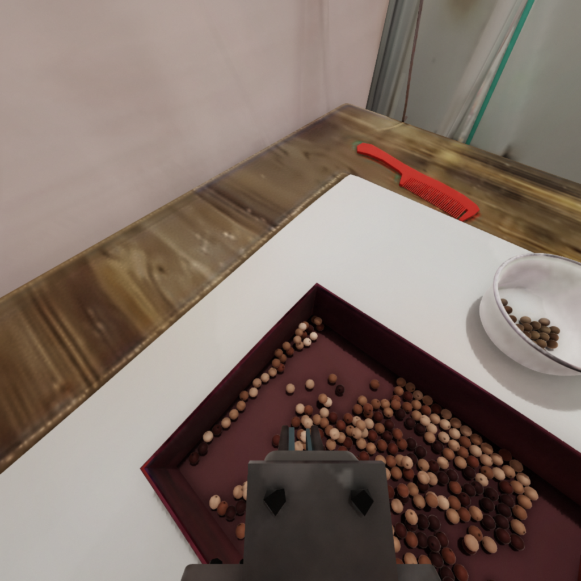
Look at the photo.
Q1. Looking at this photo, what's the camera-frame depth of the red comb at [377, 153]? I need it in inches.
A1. It's about 17.1 inches away.

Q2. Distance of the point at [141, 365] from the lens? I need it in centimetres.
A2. Maybe 23.6 centimetres.

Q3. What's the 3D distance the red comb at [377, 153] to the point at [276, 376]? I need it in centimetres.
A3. approx 41.2 centimetres

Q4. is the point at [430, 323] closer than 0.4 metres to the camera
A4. Yes

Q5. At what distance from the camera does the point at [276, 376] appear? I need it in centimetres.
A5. 22.8 centimetres, roughly.

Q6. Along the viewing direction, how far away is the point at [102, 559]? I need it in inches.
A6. Roughly 6.5 inches from the viewpoint.

